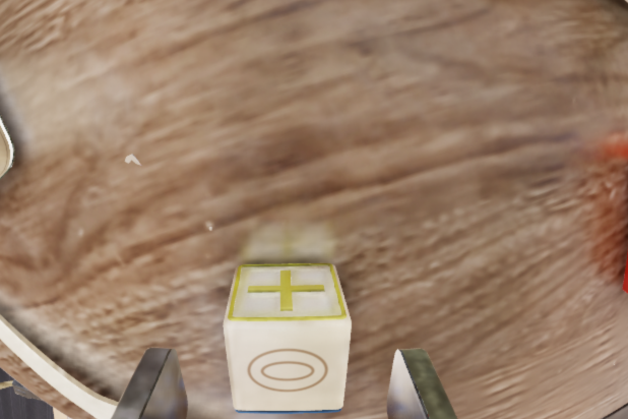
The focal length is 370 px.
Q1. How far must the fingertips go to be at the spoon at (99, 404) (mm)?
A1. 87 millimeters away.

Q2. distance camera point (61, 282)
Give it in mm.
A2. The depth is 112 millimeters.

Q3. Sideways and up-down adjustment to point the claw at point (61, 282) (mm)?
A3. It needs 80 millimeters left and 7 millimeters up.

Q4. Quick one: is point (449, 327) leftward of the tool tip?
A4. No

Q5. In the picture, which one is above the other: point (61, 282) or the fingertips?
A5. Point (61, 282) appears above the fingertips in the picture.

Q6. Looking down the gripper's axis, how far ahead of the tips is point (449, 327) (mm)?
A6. 30 millimeters in the pointing direction.

